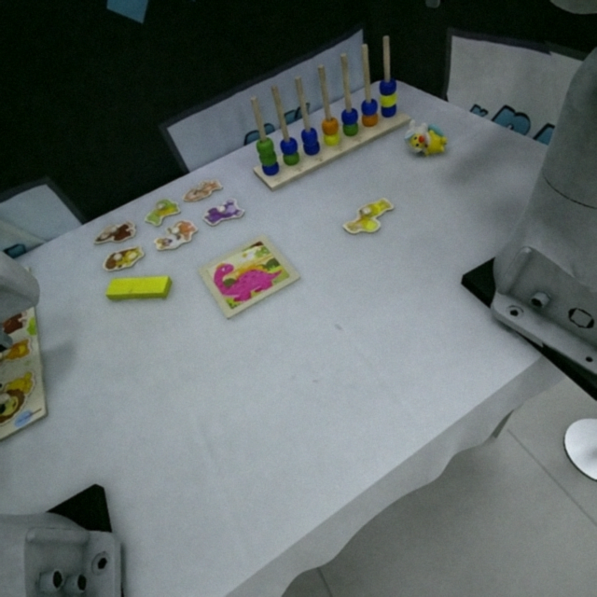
Prompt: How far does the camera sit from the wooden dinosaur puzzle board at (x=212, y=286) in centimetres?
Response: 54.8

Prompt: From where this photo was taken, how far away is the wooden animal peg puzzle board at (x=17, y=327) in centimetres?
Response: 56.5

Prompt: So how far away from us is the point at (x=23, y=457) in this picture in centimetres?
Response: 44.2

Prompt: How far back from the lens is the point at (x=484, y=443) in centimetres?
Response: 106.3

Prompt: Quick one: depth of the point at (x=381, y=231) in centimetres?
Response: 56.5

Prompt: Which one is less deep in the scene, the point at (x=86, y=324) or the point at (x=411, y=414)?
Response: point at (x=411, y=414)

Prompt: Estimate the distance that separates the wooden animal peg puzzle board at (x=17, y=327) and the wooden dinosaur puzzle board at (x=212, y=286). Measure in centimetres.
Response: 28.3

